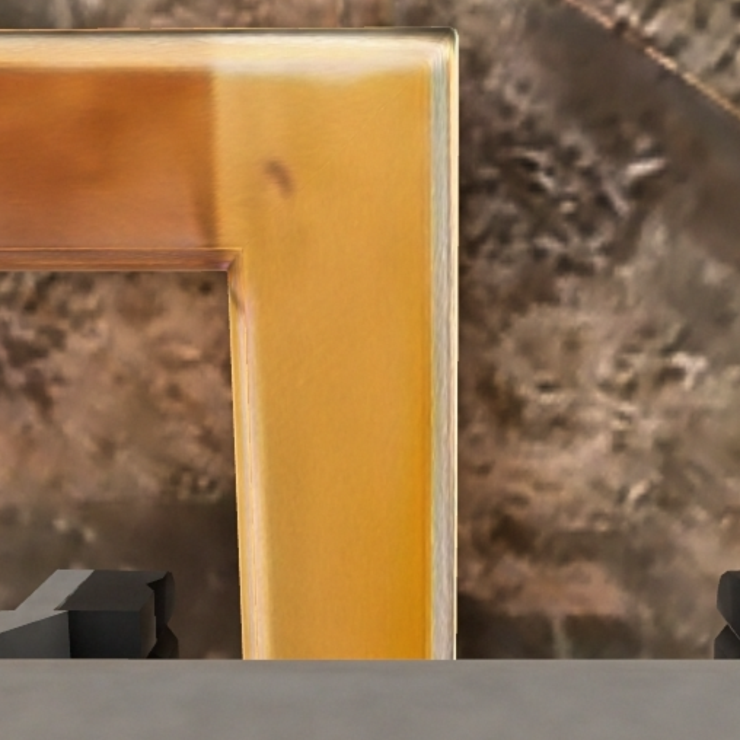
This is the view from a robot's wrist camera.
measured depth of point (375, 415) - 18.3 cm
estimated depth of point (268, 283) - 18.0 cm
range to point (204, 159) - 17.7 cm
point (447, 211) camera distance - 17.9 cm
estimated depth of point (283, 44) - 17.5 cm
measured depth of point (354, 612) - 18.9 cm
